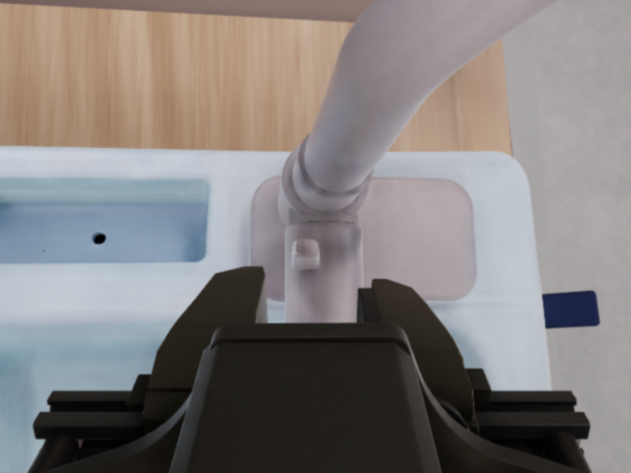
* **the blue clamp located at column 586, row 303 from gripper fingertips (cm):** 18.7
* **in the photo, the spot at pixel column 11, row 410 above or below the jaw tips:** below
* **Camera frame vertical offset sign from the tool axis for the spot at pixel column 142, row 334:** down
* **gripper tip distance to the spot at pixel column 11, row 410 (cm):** 17.6
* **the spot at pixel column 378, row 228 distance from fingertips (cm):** 8.3
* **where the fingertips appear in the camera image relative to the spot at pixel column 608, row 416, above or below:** above
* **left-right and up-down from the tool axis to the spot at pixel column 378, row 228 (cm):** right 2.4; down 1.1
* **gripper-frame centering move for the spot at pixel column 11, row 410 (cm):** left 12.8; down 9.4
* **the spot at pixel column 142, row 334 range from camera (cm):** 25.6
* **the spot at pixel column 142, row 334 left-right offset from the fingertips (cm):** left 7.0
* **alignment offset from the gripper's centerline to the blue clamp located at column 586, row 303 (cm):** right 12.8; down 6.7
